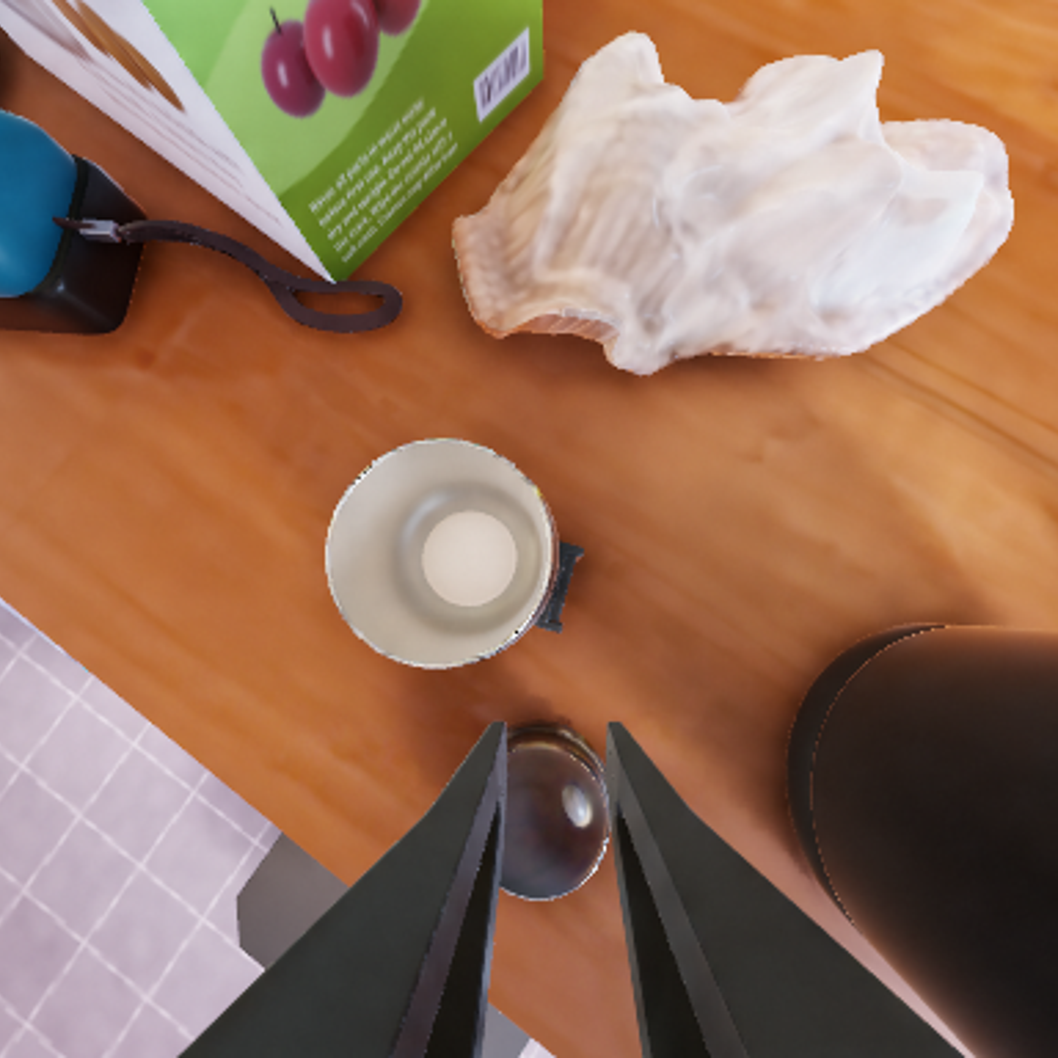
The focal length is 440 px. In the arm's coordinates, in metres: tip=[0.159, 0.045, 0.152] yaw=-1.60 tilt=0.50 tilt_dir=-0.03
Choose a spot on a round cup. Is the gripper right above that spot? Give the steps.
Round cup: at (453, 577)
Going straight down, the gripper lands at: (552, 673)
Error right in the image ≈ -0.041 m
Error up in the image ≈ 0.042 m
Image right, in the arm's axes = (cos(yaw), sin(yaw)) = (cos(-1.60), sin(-1.60)) = (-0.029, -1.000)
Image up, in the arm's axes = (-sin(yaw), cos(yaw)) = (1.000, -0.029)
Move = error right × image right + error up × image up = -0.041 × (-0.029, -1.000) + 0.042 × (1.000, -0.029) = (0.043, 0.040) m
Target = tip + move = (0.159, 0.045) + (0.043, 0.040) = (0.202, 0.085) m
Distance to move = √(0.043² + 0.040²) = 0.059 m
Lined up (within 0.02 m)? 0.059 ≥ 0.02, so no
